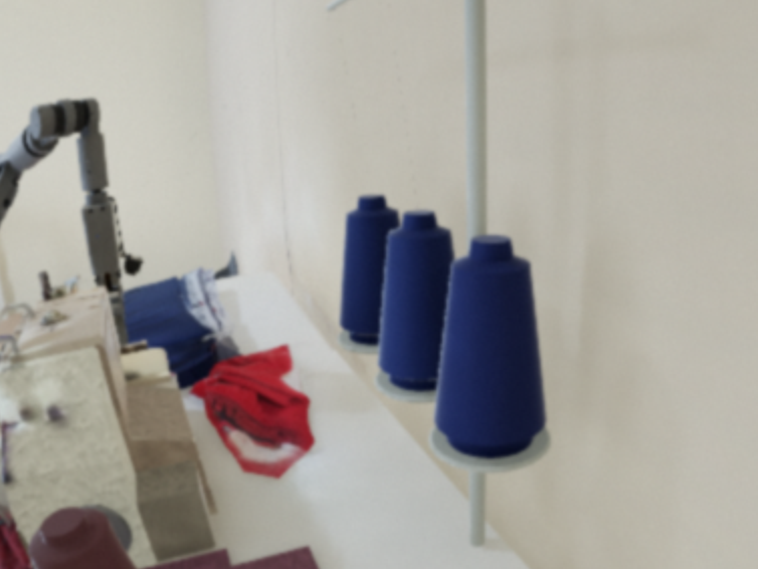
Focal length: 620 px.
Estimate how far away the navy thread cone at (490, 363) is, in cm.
38.9
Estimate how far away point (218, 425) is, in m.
0.70
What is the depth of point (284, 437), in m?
0.69
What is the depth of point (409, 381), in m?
0.48
